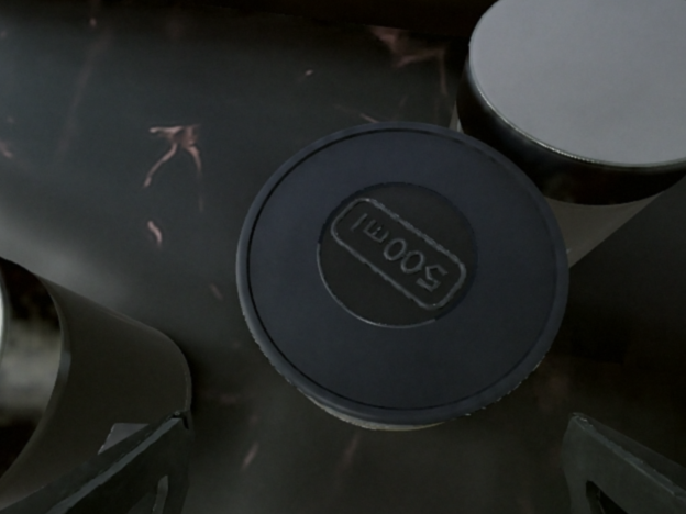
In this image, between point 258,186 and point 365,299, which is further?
point 258,186

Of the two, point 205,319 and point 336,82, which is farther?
point 336,82

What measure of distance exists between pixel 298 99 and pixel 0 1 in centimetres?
29.8

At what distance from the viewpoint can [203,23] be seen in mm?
309

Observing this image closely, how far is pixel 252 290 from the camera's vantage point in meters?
0.10

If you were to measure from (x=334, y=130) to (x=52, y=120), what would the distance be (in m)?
0.20

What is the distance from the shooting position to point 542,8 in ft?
0.41

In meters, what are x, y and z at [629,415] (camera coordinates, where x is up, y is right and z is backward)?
(-0.072, 0.130, -0.179)

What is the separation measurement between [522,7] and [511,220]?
7.5 cm

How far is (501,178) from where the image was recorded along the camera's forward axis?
11.2 centimetres

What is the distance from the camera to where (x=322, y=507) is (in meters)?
0.17

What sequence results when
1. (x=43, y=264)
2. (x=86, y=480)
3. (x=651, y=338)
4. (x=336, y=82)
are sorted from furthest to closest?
(x=336, y=82), (x=43, y=264), (x=651, y=338), (x=86, y=480)

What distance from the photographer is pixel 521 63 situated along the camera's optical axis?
4.60 inches

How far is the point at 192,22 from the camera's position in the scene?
0.31 meters

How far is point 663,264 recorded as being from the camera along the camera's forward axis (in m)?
0.21

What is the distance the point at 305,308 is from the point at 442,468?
0.12m

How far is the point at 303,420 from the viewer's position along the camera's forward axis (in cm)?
18.7

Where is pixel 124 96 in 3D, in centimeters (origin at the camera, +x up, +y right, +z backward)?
(11.7, -15.8, -28.2)

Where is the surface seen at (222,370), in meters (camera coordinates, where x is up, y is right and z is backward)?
(-0.058, -0.061, -0.199)

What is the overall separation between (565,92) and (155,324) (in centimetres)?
20.9

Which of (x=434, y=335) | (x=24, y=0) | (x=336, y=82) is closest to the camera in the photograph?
(x=434, y=335)

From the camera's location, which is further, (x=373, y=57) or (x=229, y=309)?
(x=373, y=57)

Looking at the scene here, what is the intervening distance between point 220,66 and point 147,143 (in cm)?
8.0
